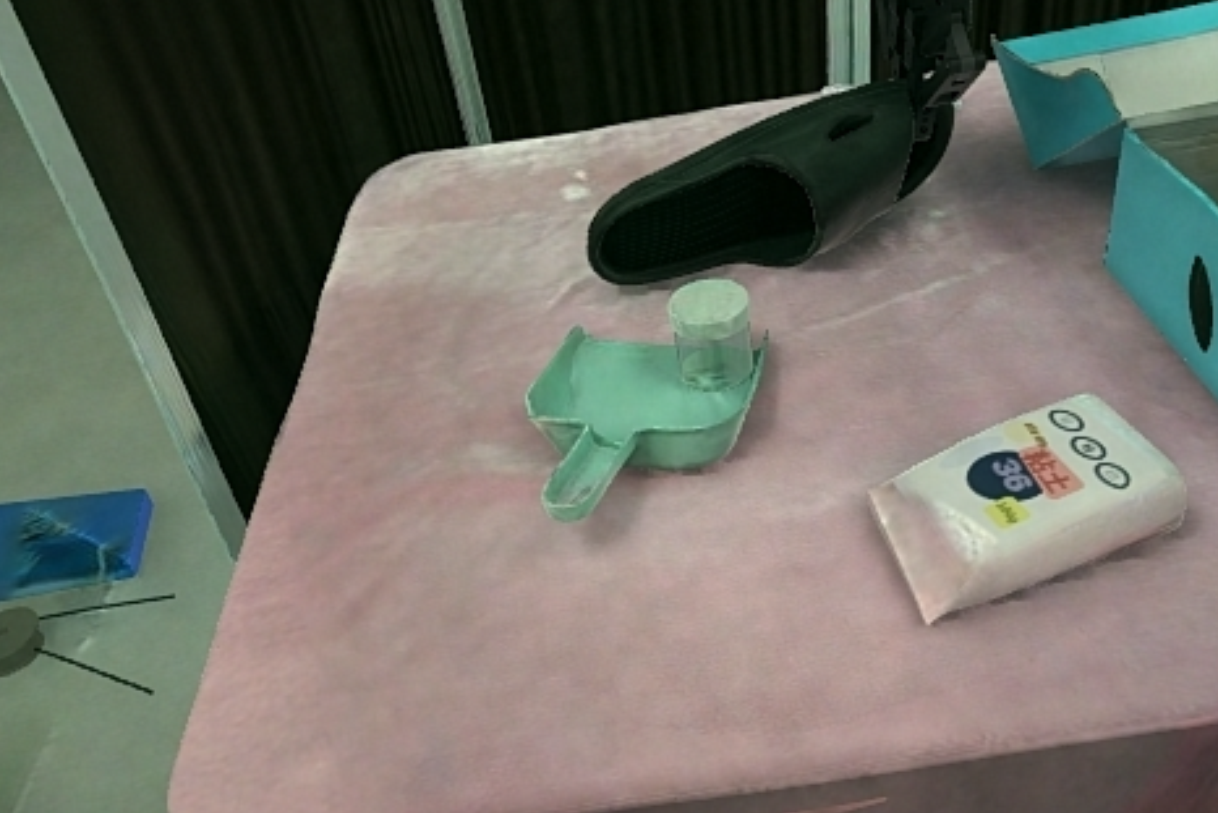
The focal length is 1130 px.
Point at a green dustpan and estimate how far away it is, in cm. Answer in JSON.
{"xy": [659, 416], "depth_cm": 67.5}
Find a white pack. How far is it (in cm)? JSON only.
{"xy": [971, 505], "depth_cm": 53.5}
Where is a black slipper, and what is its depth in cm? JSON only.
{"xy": [688, 226], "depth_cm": 78.1}
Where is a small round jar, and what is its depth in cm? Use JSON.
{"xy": [735, 354], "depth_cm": 67.5}
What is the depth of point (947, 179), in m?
0.875
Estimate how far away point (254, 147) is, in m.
1.233
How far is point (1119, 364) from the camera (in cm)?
66.1
